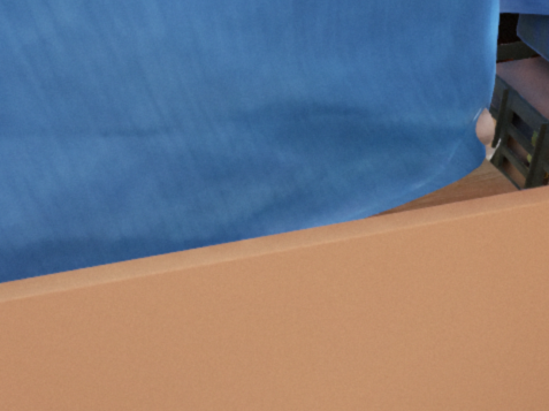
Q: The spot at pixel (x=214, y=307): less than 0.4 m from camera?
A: yep
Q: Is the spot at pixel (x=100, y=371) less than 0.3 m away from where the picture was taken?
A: yep
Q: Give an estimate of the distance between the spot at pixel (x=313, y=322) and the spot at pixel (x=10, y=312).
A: 0.082 m
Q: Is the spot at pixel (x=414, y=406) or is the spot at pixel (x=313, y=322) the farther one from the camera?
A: the spot at pixel (x=414, y=406)
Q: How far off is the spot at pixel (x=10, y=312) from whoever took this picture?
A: 0.153 m
